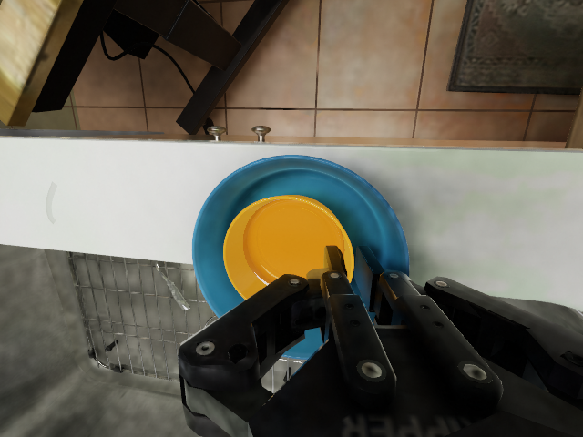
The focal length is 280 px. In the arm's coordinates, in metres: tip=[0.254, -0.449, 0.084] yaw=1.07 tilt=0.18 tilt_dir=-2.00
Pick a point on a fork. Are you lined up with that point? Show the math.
Fork: at (182, 300)
Going straight down, the gripper lands at: (344, 256)
Error right in the image ≈ -0.266 m
Error up in the image ≈ -0.212 m
Image right, in the arm's axes = (cos(yaw), sin(yaw)) = (cos(1.07), sin(1.07)) = (0.480, 0.877)
Image up, in the arm's axes = (-sin(yaw), cos(yaw)) = (-0.877, 0.480)
Move = error right × image right + error up × image up = -0.266 × (0.480, 0.877) + (-0.212) × (-0.877, 0.480) = (0.058, -0.335) m
Goal = tip + move = (0.254, -0.449) + (0.058, -0.335) = (0.312, -0.784) m
Distance to move = √(0.058² + (-0.335)²) = 0.340 m
Lined up (within 0.02 m)? 0.340 ≥ 0.02, so no
